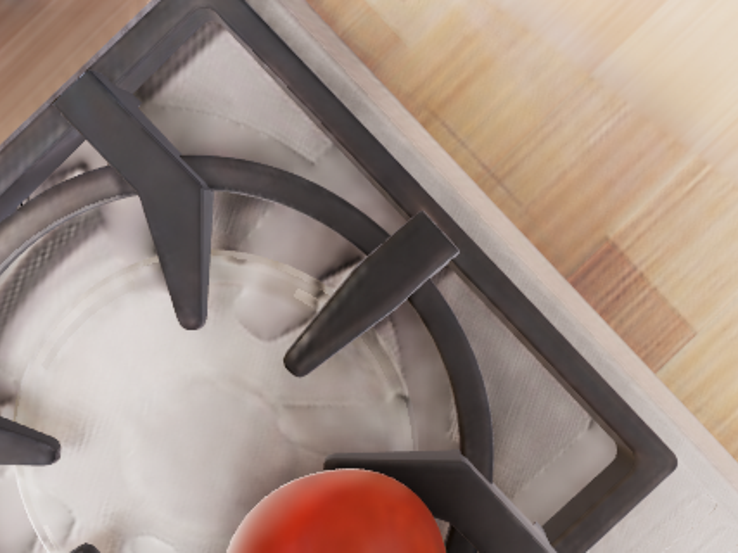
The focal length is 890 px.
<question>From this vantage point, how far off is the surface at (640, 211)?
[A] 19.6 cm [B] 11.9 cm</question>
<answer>A</answer>
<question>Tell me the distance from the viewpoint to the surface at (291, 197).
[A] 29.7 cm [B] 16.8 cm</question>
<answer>B</answer>
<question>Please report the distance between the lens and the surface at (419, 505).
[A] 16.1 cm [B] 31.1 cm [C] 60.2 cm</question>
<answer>A</answer>
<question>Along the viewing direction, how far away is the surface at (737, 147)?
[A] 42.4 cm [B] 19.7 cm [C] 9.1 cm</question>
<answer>B</answer>
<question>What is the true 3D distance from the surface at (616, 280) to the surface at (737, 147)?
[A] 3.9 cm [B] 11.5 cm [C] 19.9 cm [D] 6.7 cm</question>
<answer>A</answer>
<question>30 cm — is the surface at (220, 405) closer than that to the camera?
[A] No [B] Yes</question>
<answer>B</answer>
